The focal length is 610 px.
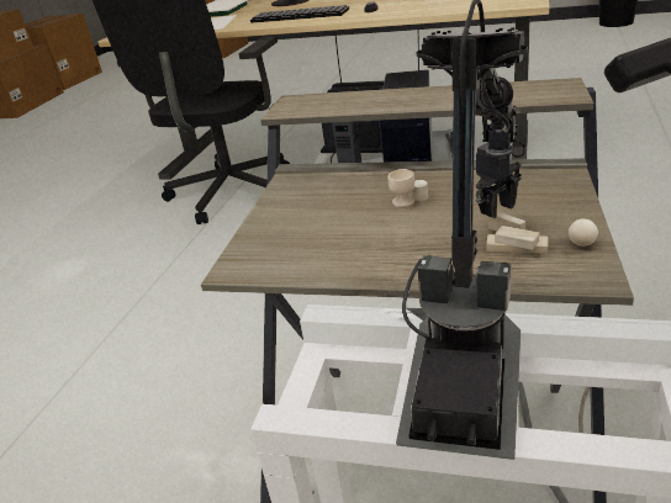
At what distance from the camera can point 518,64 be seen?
106.59 inches

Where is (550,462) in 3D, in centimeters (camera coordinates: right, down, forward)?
(22.1, 21.7, 62.5)

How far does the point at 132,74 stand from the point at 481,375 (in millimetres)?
2265

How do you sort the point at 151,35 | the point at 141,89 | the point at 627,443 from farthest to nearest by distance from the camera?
the point at 141,89
the point at 151,35
the point at 627,443

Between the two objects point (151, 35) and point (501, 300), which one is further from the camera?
point (151, 35)

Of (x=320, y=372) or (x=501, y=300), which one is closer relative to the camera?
(x=501, y=300)

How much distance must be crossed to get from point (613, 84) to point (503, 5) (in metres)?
2.056

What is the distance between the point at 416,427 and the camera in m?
0.653

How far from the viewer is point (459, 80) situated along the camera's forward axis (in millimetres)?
619

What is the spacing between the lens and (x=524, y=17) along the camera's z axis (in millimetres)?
2596

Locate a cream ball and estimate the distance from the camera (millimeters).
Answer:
[588,233], 900 millimeters

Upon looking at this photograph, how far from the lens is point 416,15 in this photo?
95.06 inches

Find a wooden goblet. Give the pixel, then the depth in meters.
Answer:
(399, 178), 1.116 meters

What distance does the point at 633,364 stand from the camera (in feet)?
2.539

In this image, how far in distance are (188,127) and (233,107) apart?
0.209 meters

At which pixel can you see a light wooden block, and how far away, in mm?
[543,247], 918 mm

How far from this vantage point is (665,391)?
0.730m

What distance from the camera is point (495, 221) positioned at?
986mm

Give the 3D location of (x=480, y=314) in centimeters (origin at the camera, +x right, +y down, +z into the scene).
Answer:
(16.7, 7.3, 70.1)

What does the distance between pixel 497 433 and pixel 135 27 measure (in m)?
2.232
